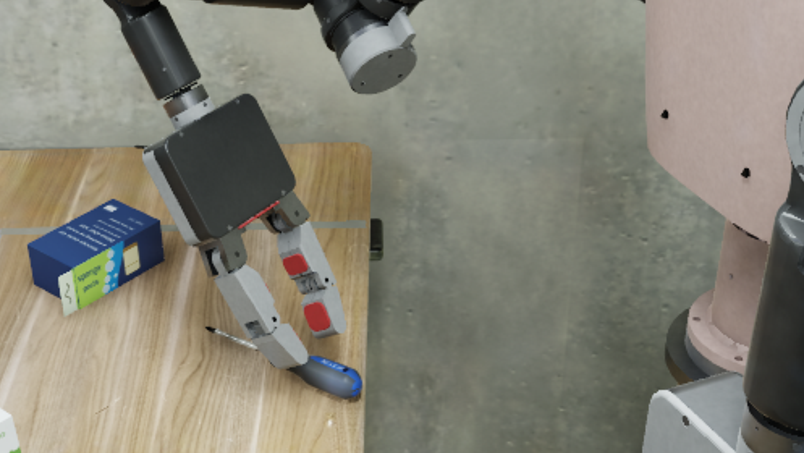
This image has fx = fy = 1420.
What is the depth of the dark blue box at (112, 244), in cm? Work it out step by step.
Physical span ≈ 17.1 cm
Opposite edges: (35, 286), (159, 220)
Span in the image = √((159 - 35)² + (286 - 220)²) = 140 px
Distance from the camera = focal length · physical span / span in the image = 1420 · 17.1 / 140 = 173.4 cm
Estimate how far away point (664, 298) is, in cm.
206.7
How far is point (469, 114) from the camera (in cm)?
194.0
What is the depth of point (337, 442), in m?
1.454
